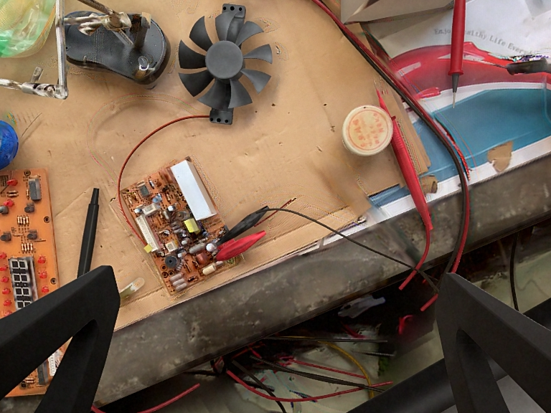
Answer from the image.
The horizontal offset in the image from the tool tip to the small brown circuit board seen at (170,229) is 0.11 m to the left.
The horizontal offset in the image from the tool tip to the red probe seen at (408,176) is 0.12 m to the right.
The straight-line distance between the gripper tips and the dark grey fan seen at (222,102) is 0.31 m.
The off-center distance of the red multimeter probe seen at (456,38) from the gripper centerline is 0.16 m to the right.
Relative to my fingers, the small round jar is on my right.
Relative to my fingers, point (362,178) is on my right.
